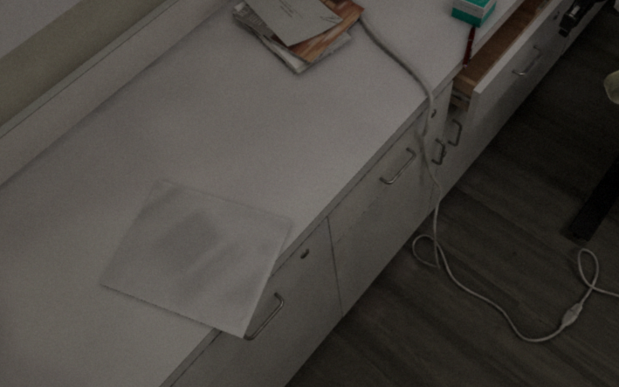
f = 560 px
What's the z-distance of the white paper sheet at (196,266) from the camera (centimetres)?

105 centimetres.

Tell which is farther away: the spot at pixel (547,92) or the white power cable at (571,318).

The spot at pixel (547,92).

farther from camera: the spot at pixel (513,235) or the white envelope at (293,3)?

The spot at pixel (513,235).

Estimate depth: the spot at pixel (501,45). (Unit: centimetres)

144 centimetres.

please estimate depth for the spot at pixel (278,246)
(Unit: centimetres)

106 centimetres.

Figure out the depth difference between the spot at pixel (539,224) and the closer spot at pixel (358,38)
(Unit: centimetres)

67 centimetres.

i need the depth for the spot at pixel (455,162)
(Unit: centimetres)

176 centimetres.

